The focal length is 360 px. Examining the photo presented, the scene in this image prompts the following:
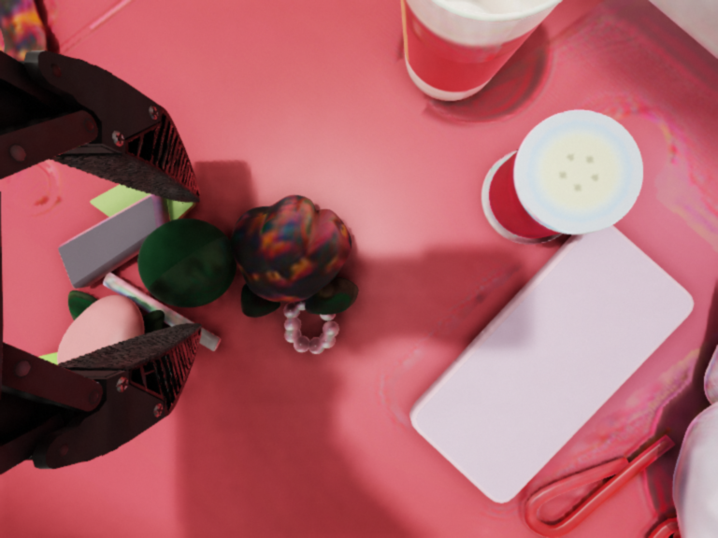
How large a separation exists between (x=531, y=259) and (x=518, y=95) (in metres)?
0.089

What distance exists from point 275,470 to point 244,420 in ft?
0.107

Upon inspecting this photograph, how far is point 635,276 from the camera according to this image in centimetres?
18.3

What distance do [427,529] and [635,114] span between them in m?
0.252

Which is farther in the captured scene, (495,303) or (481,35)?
(495,303)

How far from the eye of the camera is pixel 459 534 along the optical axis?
19.7cm

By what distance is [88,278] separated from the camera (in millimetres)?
194

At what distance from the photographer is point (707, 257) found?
19.1 centimetres

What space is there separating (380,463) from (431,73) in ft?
0.669

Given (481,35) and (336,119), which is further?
(336,119)

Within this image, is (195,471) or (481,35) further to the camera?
(195,471)

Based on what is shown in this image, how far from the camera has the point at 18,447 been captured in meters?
0.086

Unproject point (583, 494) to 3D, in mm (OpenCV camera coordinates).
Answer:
(121, 122, 194)

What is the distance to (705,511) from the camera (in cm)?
14.9

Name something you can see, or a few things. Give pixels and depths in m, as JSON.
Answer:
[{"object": "green ball", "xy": [189, 255], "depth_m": 0.161}, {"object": "phone", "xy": [493, 419], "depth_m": 0.186}, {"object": "grey block", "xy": [111, 252], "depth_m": 0.190}, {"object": "iridescent strip", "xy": [129, 291], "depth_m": 0.198}]

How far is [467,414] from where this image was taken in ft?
0.612

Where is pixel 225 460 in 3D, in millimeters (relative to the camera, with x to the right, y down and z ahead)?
(-75, 108, 202)

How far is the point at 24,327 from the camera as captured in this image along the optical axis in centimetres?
20.7
